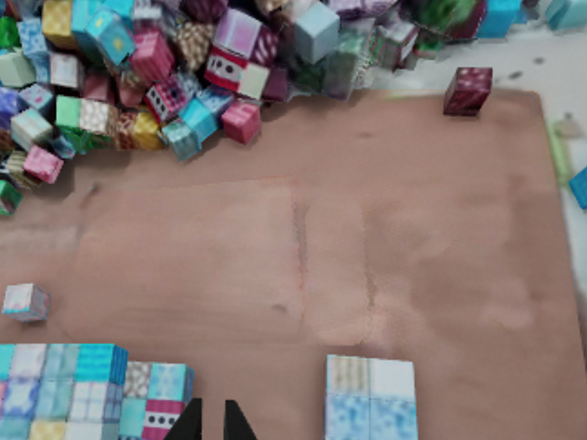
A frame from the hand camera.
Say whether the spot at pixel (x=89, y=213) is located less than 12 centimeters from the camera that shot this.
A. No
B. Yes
A
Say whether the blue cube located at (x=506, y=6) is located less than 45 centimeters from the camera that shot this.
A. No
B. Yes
B
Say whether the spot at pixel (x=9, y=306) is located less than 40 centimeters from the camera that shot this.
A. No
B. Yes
B
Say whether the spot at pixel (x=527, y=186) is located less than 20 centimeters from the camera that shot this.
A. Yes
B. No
B
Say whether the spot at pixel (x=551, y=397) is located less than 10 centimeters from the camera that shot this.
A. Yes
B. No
B
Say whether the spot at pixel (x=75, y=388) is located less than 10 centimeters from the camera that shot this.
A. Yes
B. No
B
